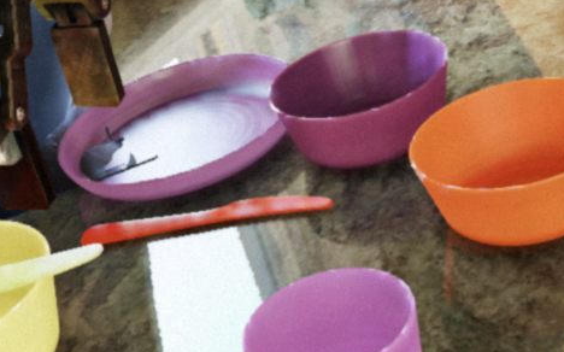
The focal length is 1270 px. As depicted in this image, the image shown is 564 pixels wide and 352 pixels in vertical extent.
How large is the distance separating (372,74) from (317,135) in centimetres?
10.6

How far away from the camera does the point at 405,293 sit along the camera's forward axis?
1.804ft

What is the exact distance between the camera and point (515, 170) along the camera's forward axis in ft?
2.51

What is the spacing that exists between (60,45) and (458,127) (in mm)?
321

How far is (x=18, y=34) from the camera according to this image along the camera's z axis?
0.43 metres

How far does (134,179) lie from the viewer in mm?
897

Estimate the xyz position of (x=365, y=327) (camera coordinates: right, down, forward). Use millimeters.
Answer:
(38, 70, 584)

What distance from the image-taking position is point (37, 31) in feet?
3.18

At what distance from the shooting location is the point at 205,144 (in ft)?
3.00

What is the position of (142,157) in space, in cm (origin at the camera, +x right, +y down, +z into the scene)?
(-10.2, -1.4, 92.3)

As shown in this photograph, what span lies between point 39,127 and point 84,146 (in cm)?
3.8

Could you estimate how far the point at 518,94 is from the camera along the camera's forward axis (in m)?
0.76

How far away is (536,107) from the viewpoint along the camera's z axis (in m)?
0.76
